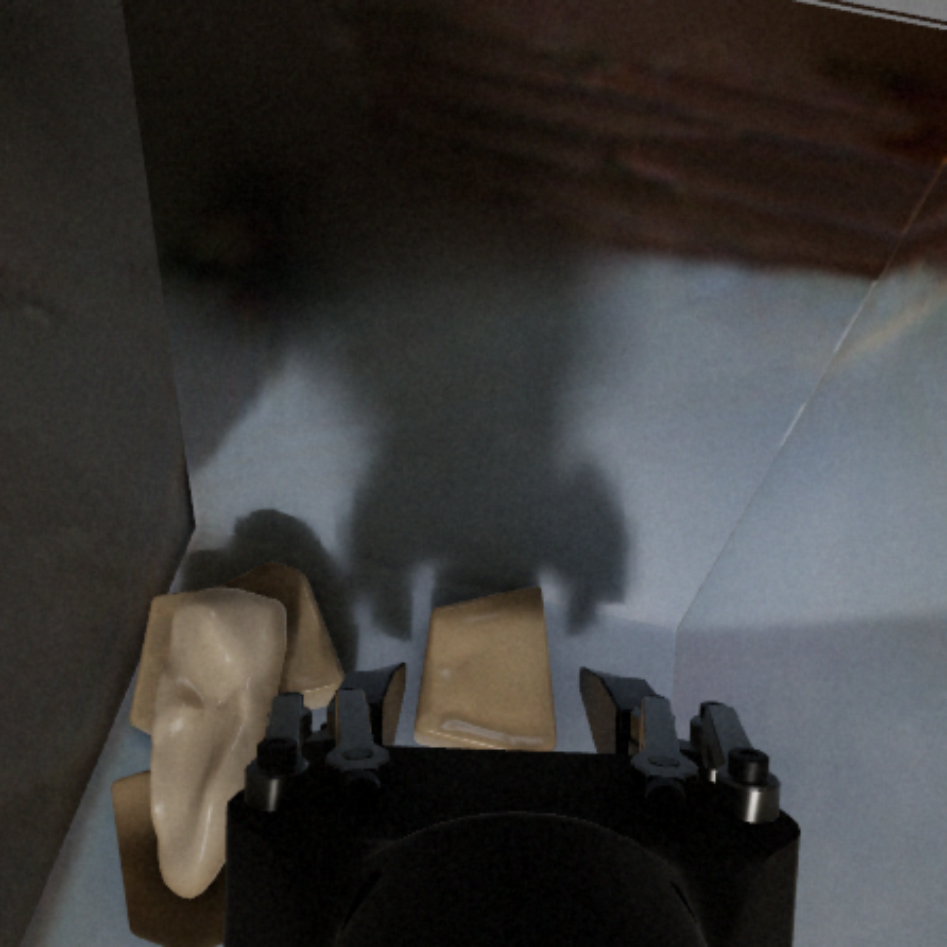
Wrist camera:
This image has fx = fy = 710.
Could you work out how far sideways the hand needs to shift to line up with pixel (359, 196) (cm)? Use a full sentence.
The lateral offset of pixel (359, 196) from the gripper fingertips is 4.8 centimetres left.
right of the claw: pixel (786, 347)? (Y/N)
Y.
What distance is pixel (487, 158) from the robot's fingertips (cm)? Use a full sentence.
Right now, pixel (487, 158) is 18.2 centimetres from the gripper tips.
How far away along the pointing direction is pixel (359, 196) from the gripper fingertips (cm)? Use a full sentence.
For the fingertips to be even with pixel (359, 196), the arm must advance 3.5 centimetres.
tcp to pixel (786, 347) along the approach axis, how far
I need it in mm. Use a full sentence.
The forward offset of pixel (786, 347) from the gripper's fingertips along the approach axis is 30 millimetres.
